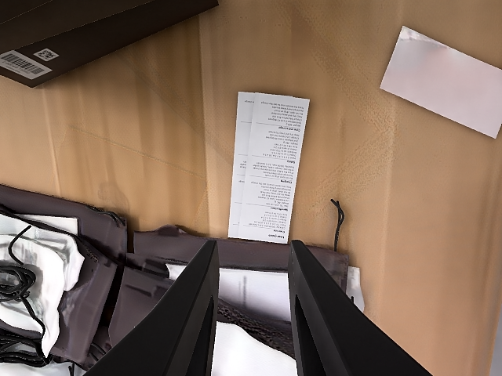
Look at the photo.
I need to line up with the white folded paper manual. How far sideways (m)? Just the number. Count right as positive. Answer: 0.022
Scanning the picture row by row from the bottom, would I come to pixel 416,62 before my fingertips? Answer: Nope.
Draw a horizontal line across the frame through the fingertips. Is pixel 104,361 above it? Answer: Nope.
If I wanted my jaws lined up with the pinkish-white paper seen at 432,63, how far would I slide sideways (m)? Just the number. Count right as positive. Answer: 0.154
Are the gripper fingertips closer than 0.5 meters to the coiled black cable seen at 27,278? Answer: Yep.
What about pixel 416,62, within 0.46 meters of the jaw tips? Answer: Yep.
